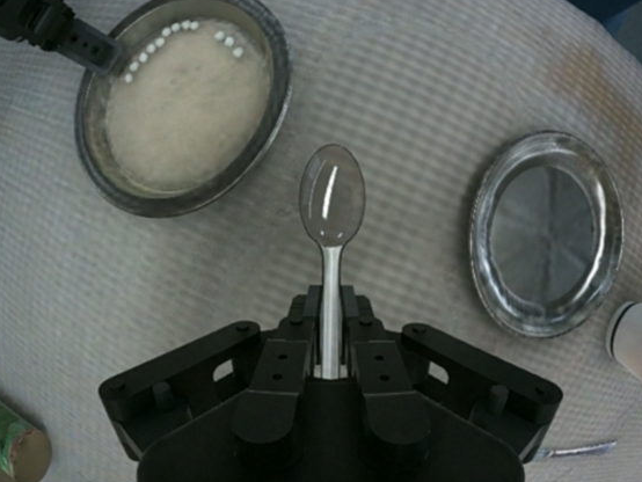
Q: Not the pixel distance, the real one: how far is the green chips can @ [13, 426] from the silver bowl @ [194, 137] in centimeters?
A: 34.1
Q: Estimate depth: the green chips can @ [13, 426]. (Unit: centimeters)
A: 18.6
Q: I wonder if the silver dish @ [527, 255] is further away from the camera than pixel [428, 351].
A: Yes.
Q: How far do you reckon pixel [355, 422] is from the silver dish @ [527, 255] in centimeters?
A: 18.1
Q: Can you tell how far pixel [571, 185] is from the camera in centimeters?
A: 18.1
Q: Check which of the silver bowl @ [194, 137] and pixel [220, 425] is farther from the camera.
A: silver bowl @ [194, 137]
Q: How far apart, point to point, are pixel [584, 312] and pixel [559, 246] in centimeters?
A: 5.6
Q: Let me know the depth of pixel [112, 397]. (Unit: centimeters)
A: 6.5
